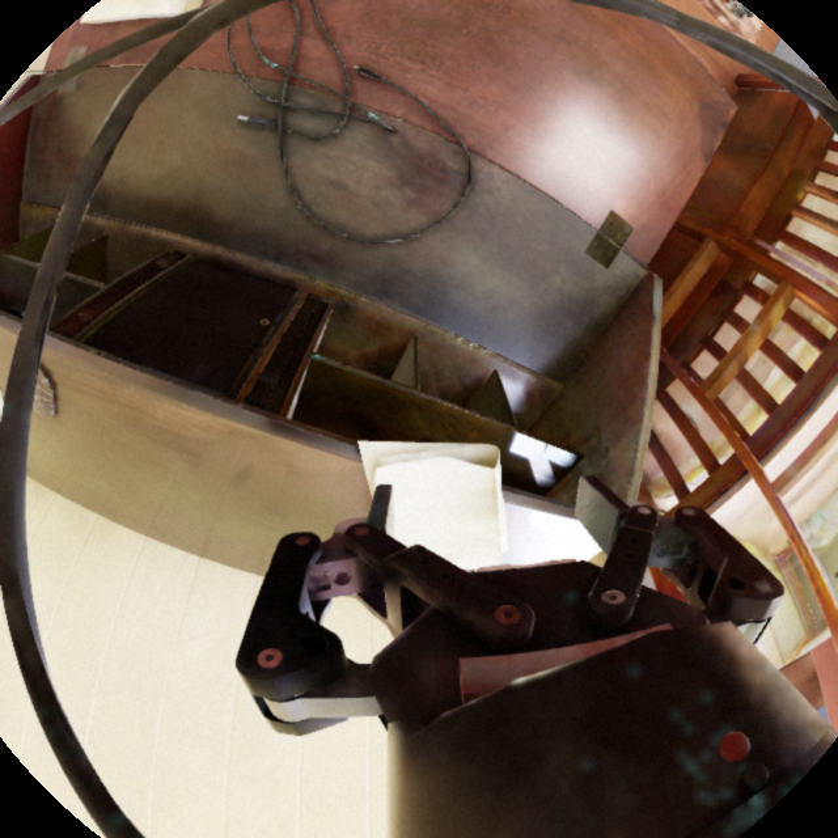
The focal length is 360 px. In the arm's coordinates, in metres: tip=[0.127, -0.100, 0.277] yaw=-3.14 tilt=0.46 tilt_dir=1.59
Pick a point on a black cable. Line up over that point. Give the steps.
Black cable: pixel (259, 121)
Going straight down, the gripper lands at: (437, 273)
Error right in the picture ~ -0.192 m
Error up in the picture ~ 0.208 m
Picture right, in the arm's axes = (cos(yaw), sin(yaw)) = (cos(-3.14), sin(-3.14)) = (-1.000, -0.002)
Picture up, in the arm's axes = (-sin(yaw), cos(yaw)) = (0.002, -1.000)
Move = error right * picture right + error up * picture up = -0.192 * (-1.000, -0.002) + 0.208 * (0.002, -1.000) = (0.192, -0.208) m
New position = tip + move = (0.127, -0.100) + (0.192, -0.208) = (0.319, -0.308) m
Distance to move = sqrt(0.192**2 + (-0.208)**2) = 0.283 m
Lined up to begin with (within 0.02 m)? 0.283 >= 0.02, so no
